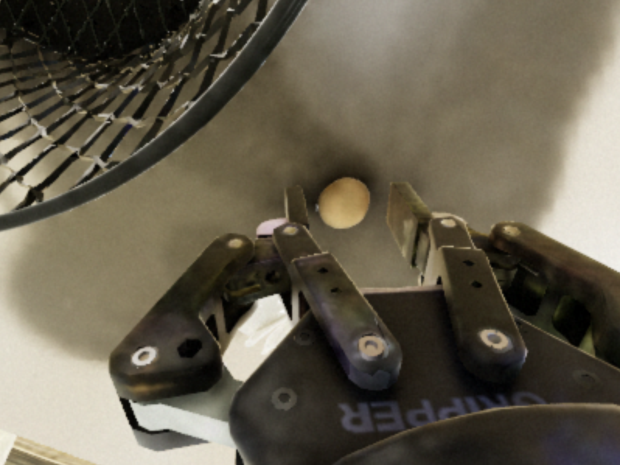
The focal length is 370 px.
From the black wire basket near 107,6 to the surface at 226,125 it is 0.057 m.
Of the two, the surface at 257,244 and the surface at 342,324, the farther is the surface at 257,244.
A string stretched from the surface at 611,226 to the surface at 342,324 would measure 0.195 m.
